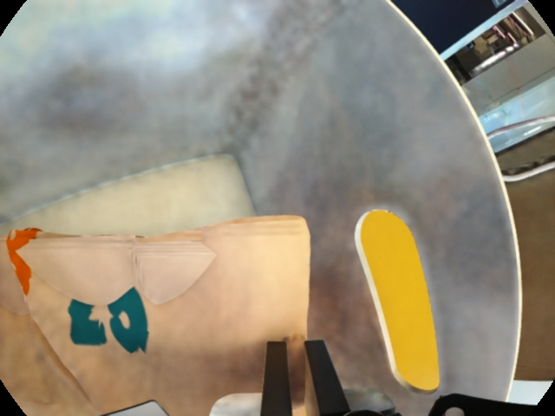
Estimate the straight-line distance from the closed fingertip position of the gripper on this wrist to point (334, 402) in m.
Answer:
0.035

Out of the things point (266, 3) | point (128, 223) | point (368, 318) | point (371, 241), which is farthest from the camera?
point (371, 241)

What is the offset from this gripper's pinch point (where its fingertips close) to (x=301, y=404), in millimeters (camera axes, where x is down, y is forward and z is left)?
(11, -12, -2)

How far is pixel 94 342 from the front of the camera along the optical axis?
0.066 m

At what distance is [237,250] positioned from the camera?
73 mm

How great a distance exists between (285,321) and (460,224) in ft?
0.219

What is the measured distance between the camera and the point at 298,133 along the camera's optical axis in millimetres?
107

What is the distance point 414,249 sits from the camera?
25.6 cm

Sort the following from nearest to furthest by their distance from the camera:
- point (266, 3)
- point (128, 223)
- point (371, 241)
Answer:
point (266, 3)
point (128, 223)
point (371, 241)

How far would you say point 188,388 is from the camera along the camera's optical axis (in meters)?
0.066

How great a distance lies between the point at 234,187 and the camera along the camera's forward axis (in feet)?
0.578

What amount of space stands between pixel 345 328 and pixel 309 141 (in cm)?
10.5

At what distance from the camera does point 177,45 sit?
0.223 ft

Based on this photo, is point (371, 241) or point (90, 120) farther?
point (371, 241)

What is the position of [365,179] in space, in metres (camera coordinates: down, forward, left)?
(-0.011, 0.081, -0.034)

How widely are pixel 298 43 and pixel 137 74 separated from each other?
0.072 m

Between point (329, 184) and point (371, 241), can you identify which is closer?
point (329, 184)

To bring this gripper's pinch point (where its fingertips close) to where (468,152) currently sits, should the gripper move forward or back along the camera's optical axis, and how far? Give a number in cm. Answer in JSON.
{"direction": "back", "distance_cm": 2.4}

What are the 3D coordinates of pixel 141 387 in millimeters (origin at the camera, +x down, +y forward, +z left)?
(81, 65, 61)

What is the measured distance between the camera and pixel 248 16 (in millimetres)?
67

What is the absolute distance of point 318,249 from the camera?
119mm

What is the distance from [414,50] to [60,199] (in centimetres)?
22.2

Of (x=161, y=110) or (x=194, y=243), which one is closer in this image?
(x=194, y=243)

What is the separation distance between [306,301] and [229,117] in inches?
4.61

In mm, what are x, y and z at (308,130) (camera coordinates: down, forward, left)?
(-36, 100, -14)

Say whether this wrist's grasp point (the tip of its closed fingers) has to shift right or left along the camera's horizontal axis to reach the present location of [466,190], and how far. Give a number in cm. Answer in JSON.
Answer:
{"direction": "right", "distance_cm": 4.7}

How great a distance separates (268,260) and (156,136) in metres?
0.104
